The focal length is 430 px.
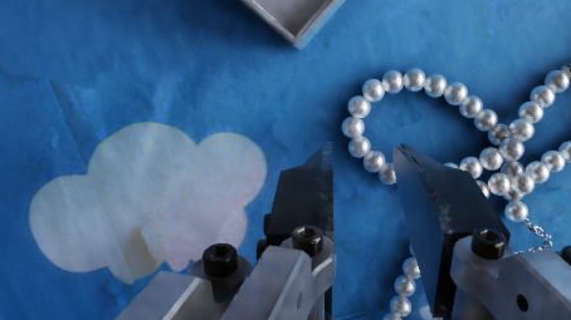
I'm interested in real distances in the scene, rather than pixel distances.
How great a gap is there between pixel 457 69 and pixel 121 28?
12.2cm

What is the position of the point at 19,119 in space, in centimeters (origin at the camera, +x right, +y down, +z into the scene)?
(-9.6, -1.5, 17.0)

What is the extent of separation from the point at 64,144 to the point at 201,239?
6.1 centimetres

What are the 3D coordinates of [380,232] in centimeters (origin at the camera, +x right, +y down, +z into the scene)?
(3.8, 2.9, 16.5)

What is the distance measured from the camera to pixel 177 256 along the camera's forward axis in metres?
0.176

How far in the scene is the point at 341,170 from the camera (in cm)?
16.2

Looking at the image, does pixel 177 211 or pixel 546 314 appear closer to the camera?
pixel 546 314

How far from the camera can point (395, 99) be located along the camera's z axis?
15.5 centimetres

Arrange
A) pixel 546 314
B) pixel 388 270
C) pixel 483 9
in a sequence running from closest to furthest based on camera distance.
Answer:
pixel 546 314 < pixel 483 9 < pixel 388 270

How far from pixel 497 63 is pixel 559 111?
3.0cm

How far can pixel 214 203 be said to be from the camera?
0.171 m

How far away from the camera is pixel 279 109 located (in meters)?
0.161

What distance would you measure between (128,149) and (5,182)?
0.048m

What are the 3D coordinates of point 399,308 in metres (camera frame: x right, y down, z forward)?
(0.044, 0.057, 0.161)

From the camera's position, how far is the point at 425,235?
0.091m

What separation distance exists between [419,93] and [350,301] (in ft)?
0.286

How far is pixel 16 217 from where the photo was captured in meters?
0.178

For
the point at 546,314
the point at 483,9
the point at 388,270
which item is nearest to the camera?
the point at 546,314

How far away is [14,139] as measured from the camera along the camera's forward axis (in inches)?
6.78

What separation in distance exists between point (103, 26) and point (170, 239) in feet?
0.269

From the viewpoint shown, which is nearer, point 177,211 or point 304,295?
point 304,295

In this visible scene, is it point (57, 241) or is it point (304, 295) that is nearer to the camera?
point (304, 295)

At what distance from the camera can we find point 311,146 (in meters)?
0.162
